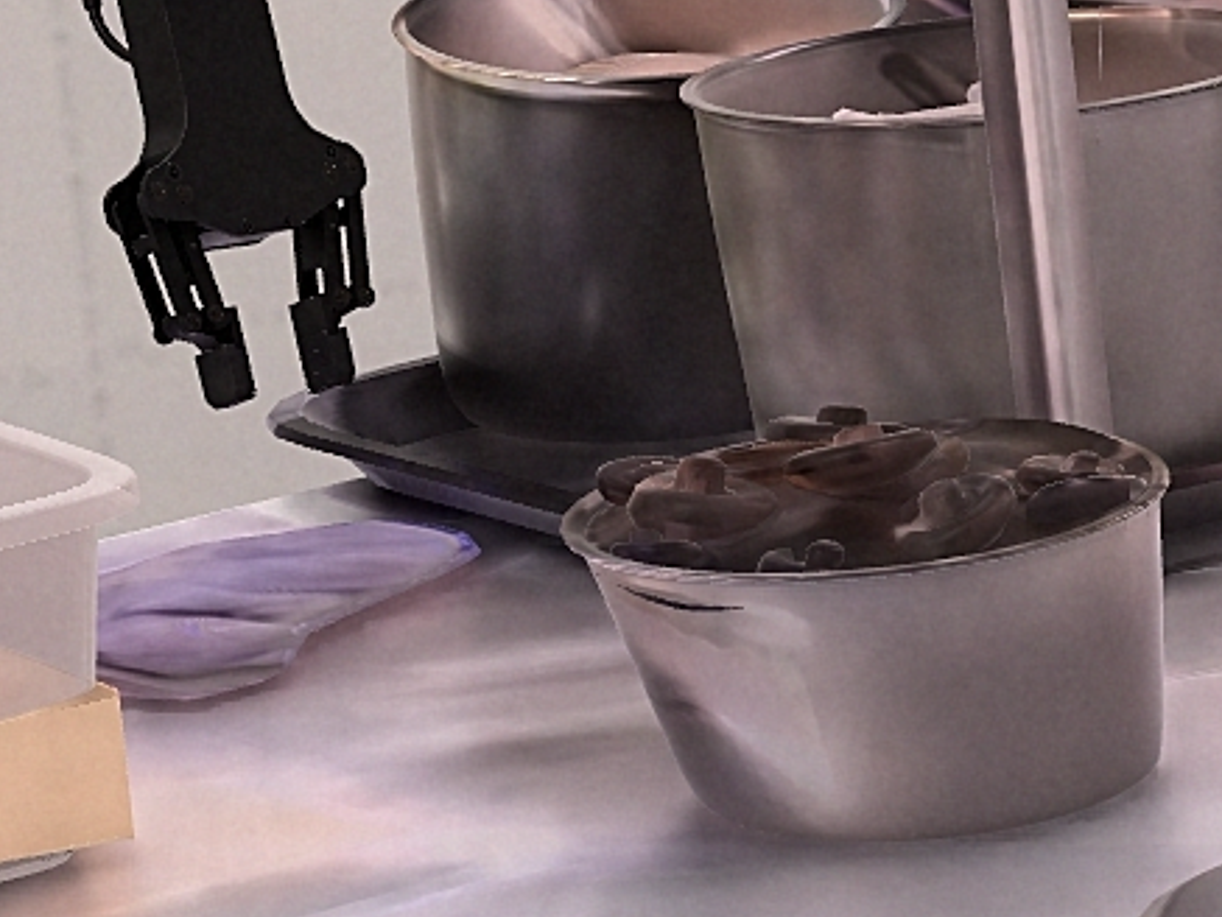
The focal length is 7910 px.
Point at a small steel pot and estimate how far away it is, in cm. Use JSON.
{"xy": [974, 641], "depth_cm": 222.1}
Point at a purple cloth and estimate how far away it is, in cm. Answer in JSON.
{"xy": [180, 605], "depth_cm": 254.7}
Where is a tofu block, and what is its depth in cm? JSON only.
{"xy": [29, 798], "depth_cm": 228.0}
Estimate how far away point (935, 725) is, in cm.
222.7
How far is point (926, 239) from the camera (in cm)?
251.4
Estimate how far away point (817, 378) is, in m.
2.551
